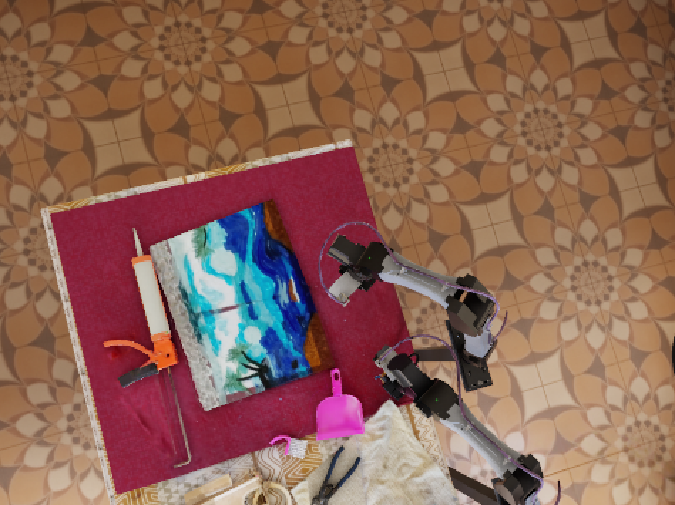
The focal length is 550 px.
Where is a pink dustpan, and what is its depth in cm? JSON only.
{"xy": [335, 418], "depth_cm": 149.6}
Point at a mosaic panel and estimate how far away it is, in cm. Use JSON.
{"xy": [278, 326], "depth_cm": 150.2}
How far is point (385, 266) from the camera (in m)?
1.23
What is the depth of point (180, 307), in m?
1.48
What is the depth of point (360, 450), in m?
1.49
